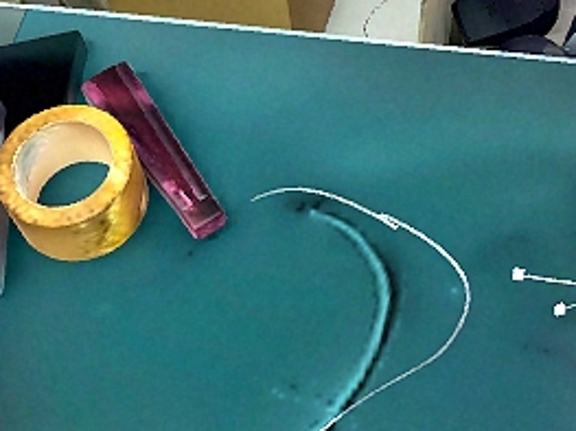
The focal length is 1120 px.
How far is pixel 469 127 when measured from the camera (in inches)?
36.10

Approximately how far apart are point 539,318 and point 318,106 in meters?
0.26

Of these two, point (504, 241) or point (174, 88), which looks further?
point (174, 88)

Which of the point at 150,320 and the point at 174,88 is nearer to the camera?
the point at 150,320

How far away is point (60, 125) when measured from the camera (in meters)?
0.89

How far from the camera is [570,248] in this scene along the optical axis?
0.86 metres

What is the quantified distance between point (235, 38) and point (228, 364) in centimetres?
30.5

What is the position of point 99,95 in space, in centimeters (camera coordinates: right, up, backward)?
(-15.8, 10.1, -94.0)

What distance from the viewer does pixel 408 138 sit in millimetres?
918

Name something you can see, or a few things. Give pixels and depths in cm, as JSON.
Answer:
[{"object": "tape roll", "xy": [62, 239], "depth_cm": 85.9}]

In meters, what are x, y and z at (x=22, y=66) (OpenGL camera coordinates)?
(-0.227, 0.128, -0.959)

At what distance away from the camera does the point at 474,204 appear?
882 mm

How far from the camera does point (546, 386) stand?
2.640 feet

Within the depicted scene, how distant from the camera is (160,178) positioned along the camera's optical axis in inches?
35.16

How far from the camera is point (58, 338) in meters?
0.86

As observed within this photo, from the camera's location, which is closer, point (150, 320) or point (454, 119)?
point (150, 320)

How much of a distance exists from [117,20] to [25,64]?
0.10 m

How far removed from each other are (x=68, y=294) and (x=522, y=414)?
0.36 m
